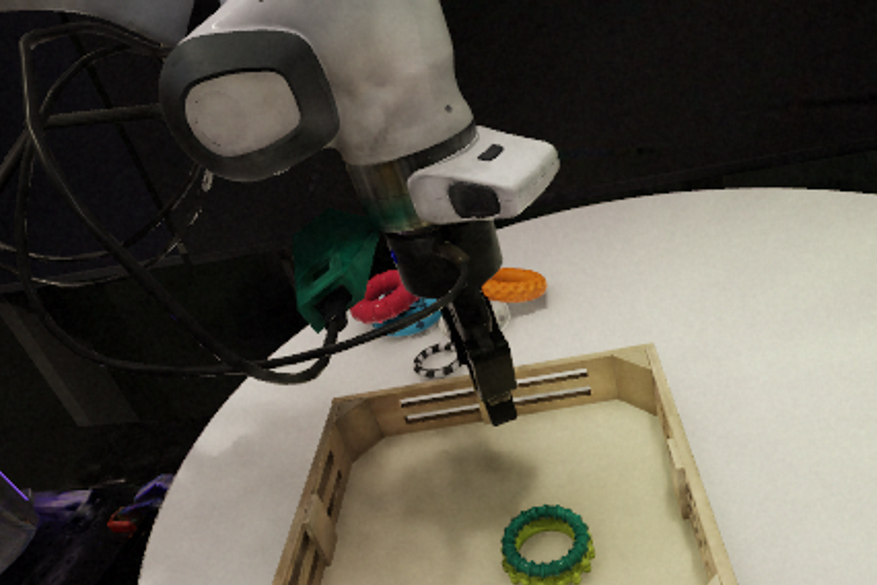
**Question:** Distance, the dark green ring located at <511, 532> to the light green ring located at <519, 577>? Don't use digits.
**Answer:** three centimetres

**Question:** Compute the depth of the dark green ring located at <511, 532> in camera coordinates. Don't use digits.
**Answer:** fifty-one centimetres

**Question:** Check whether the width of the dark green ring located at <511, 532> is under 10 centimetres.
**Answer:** yes

